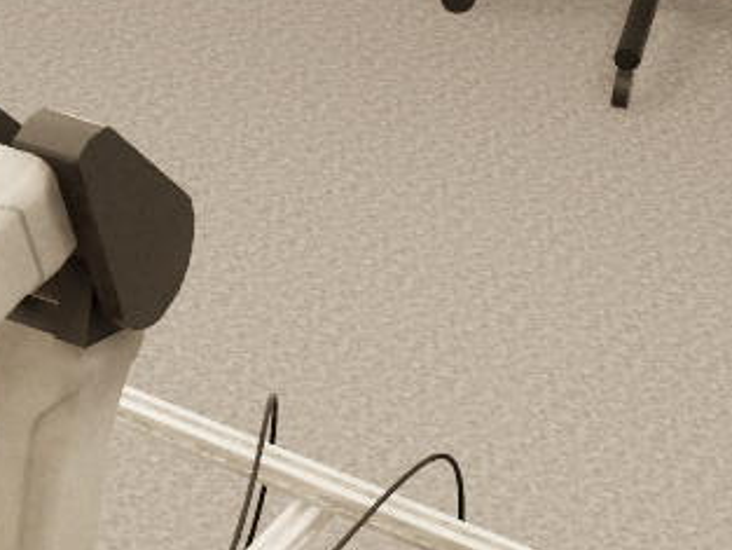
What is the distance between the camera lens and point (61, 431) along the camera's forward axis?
899mm

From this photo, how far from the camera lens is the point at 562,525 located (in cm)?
233.0

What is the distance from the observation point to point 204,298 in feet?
8.735

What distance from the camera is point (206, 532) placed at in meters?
2.296

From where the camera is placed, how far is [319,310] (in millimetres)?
2652

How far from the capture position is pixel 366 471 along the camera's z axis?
7.852ft

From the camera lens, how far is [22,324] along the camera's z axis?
88.9 cm

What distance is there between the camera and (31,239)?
0.816 metres
